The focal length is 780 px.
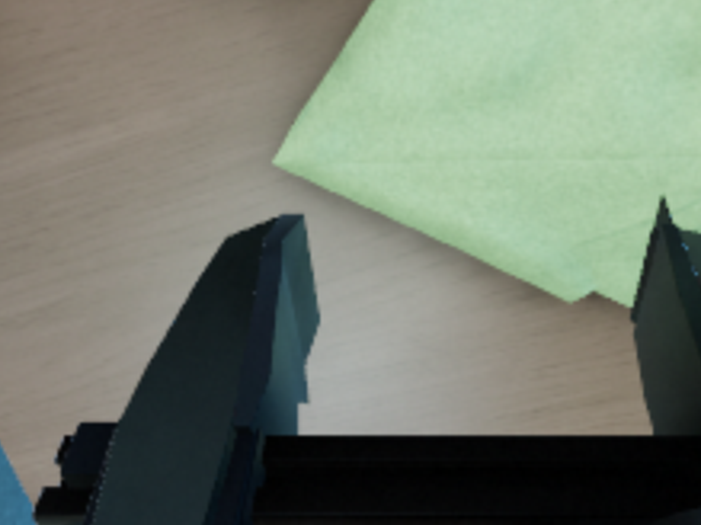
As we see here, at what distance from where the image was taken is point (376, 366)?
0.999ft

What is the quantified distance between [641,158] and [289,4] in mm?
127

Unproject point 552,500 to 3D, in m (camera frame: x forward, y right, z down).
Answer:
(0.087, 0.023, 0.026)

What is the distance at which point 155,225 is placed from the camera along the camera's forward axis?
30.1cm

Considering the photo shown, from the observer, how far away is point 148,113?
0.935ft

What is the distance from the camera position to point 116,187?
0.978 ft

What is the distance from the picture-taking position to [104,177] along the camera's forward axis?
0.977ft

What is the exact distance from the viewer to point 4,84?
11.49 inches

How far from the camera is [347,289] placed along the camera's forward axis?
29.5 centimetres

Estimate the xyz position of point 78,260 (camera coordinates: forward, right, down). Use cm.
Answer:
(31.2, -10.3, -0.2)

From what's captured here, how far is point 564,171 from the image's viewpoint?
0.24 meters

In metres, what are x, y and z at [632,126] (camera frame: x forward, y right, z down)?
(0.226, 0.086, -0.041)

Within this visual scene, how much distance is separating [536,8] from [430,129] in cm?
5.1

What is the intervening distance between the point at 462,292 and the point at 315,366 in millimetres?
66

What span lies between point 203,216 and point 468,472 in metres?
0.22

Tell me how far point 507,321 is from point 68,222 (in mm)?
169

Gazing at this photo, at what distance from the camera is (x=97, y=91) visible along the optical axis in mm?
286
